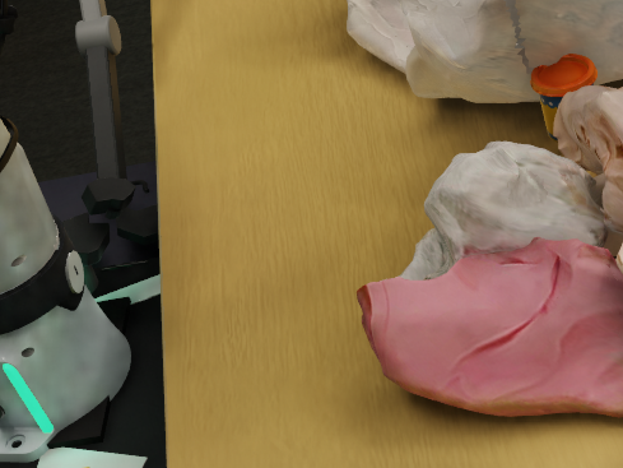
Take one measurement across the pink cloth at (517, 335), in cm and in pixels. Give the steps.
Physical size ≈ 11.2 cm
Opposite edges: (517, 415), (519, 248)
Size in pixels = √((519 - 517)² + (415 - 248)²) = 167 px
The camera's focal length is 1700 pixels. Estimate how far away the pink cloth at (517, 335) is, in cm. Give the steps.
Distance = focal length · physical size / size in pixels = 1700 · 11.2 / 167 = 114.0 cm
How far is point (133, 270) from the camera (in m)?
1.531
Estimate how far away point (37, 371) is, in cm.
134.1
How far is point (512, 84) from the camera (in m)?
1.336
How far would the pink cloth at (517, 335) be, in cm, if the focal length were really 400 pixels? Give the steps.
Distance = focal length · physical size / size in pixels = 400 · 11.2 / 167 = 26.8 cm
